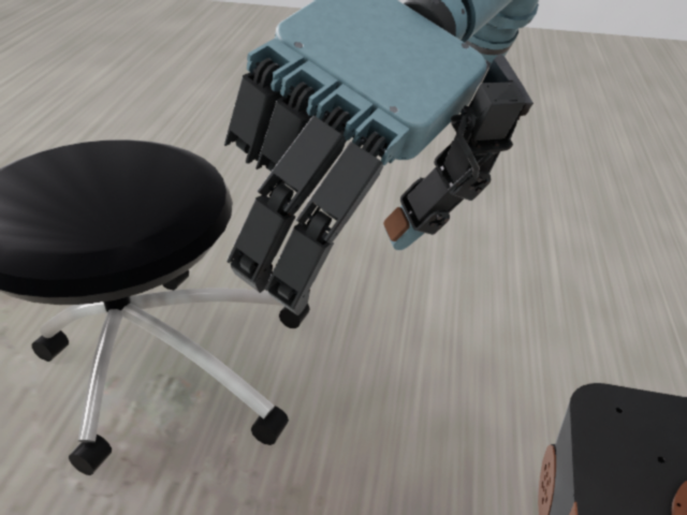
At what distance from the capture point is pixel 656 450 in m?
1.103

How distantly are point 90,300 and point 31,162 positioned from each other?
0.417 meters

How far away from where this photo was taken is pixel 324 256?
14.67 inches

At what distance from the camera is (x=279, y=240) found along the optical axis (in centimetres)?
38.0

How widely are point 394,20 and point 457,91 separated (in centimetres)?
6.5

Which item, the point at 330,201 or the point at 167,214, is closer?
the point at 330,201

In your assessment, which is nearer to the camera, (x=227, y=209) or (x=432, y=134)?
(x=432, y=134)

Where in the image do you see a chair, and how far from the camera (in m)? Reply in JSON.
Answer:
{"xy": [110, 202], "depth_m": 1.302}

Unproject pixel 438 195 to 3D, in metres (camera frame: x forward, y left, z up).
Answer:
(0.438, -0.062, 0.040)

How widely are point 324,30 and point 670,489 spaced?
3.158 feet

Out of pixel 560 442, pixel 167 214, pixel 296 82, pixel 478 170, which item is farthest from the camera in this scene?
pixel 167 214

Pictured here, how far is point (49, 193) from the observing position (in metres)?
1.321

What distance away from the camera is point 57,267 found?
3.776ft

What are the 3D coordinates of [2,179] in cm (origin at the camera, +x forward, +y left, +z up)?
(135.8, 68.4, 15.6)

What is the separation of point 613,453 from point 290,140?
93.3 centimetres

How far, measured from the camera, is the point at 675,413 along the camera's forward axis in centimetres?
116.7

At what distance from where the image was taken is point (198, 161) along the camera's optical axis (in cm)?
145.6

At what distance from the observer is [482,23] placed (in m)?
0.459
